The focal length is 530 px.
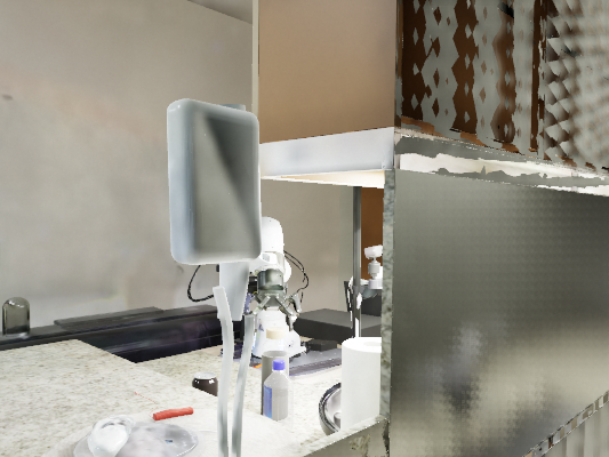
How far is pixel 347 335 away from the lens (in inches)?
92.24

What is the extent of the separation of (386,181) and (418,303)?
20.5 cm

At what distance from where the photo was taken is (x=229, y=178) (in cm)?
56.8

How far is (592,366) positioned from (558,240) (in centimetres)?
47.1

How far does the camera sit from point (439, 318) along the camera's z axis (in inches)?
34.98

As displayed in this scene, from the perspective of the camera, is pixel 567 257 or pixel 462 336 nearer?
pixel 462 336

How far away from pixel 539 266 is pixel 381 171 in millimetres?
420

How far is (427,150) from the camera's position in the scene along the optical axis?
84.8 cm

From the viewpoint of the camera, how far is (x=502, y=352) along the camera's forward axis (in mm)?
1069

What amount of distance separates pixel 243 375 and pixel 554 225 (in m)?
0.936

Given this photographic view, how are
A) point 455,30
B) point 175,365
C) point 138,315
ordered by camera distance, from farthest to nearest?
point 138,315, point 175,365, point 455,30

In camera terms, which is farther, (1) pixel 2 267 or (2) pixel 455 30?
(1) pixel 2 267

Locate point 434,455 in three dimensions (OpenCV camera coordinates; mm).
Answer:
(220, 383, 891)

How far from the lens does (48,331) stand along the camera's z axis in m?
2.693

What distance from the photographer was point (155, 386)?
1230 mm

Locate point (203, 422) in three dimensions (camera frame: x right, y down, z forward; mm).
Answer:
(-193, 371, 1011)

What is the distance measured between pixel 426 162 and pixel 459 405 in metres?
0.439

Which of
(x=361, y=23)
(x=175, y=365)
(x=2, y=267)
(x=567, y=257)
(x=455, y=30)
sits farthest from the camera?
(x=2, y=267)

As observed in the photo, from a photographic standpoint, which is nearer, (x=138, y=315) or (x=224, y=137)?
(x=224, y=137)

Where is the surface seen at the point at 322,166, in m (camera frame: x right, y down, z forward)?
(0.031, -0.104, 0.882)

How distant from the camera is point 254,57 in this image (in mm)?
1003

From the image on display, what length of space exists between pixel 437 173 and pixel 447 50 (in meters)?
0.207

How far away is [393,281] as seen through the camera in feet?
2.594
